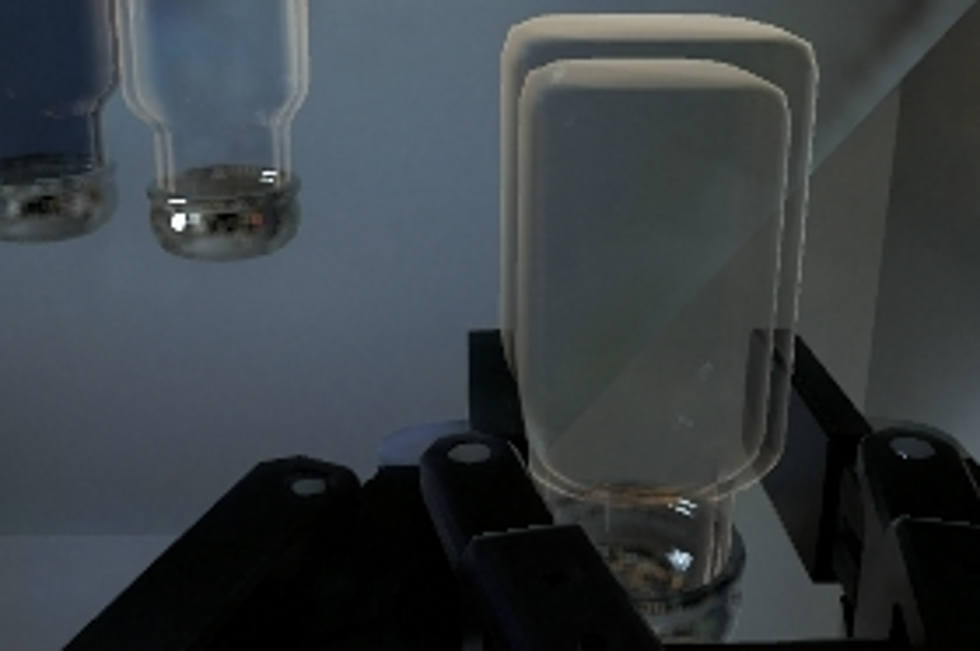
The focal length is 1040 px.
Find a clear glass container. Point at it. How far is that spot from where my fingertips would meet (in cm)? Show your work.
Where the fingertips would meet: pixel (625, 383), depth ≈ 17.0 cm
Clear glass container: pixel (649, 267), depth ≈ 13.3 cm
Forward = object depth − fingertip depth = 13.3 − 17.0 = -3.7 cm
Right of the fingertips ≈ -0.2 cm
Down from the fingertips ≈ -2.1 cm
Total distance = √(forward² + right² + down²) = √((-3.7)² + (-0.2)² + (-2.1)²) = 4.3 cm
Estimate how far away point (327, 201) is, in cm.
35.5
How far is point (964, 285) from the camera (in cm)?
61.7
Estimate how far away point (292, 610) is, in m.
0.115
